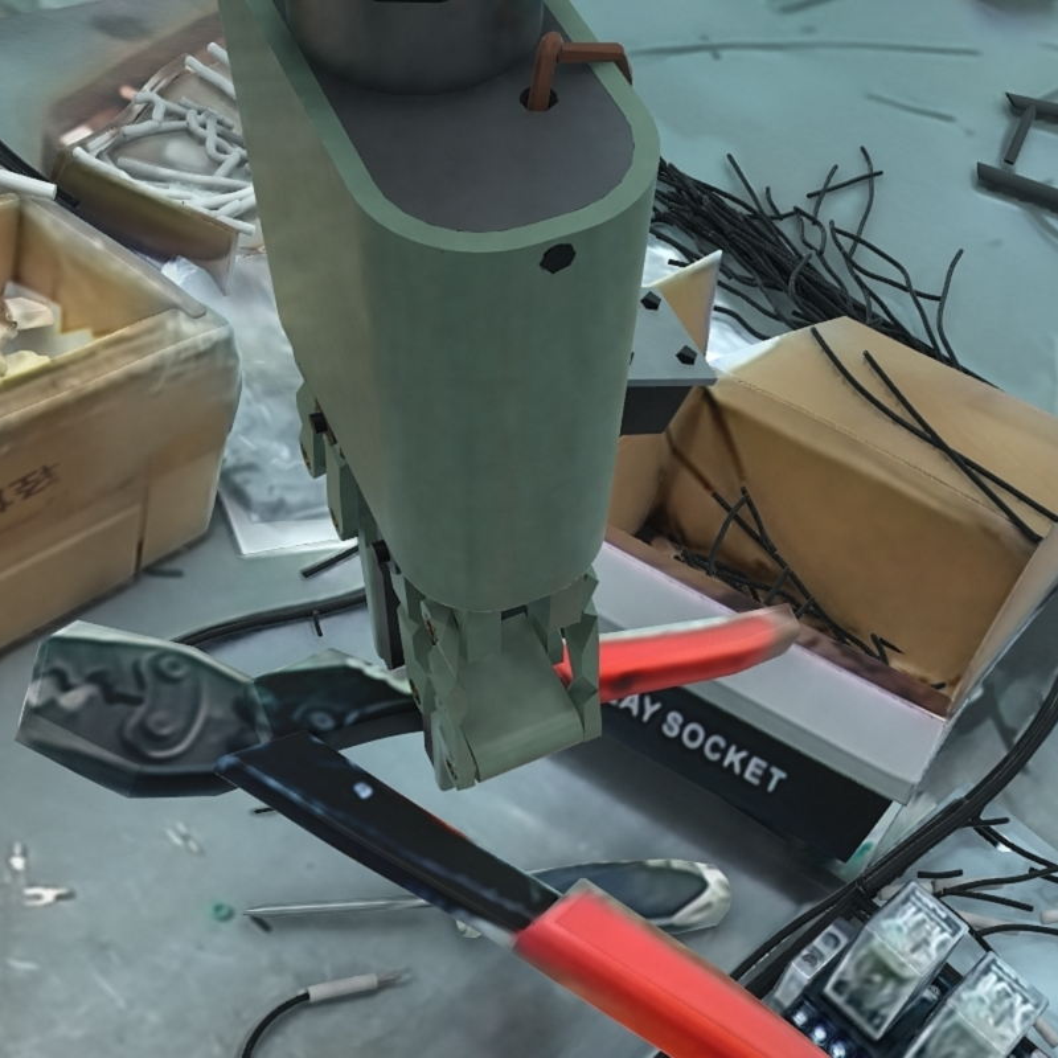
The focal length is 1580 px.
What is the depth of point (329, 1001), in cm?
47.3
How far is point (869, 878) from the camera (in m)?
0.509
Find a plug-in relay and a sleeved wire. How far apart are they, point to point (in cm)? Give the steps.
Plug-in relay: pixel (910, 939), depth ≈ 44.5 cm
Sleeved wire: pixel (328, 989), depth ≈ 47.1 cm
Gap across the image ≈ 16.9 cm
Depth gap = 47.1 − 44.5 = 2.6 cm
Straight-line distance = √(gap across the image² + depth gap²) = √(16.9² + 2.6²) = 17.1 cm
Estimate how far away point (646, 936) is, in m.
0.347
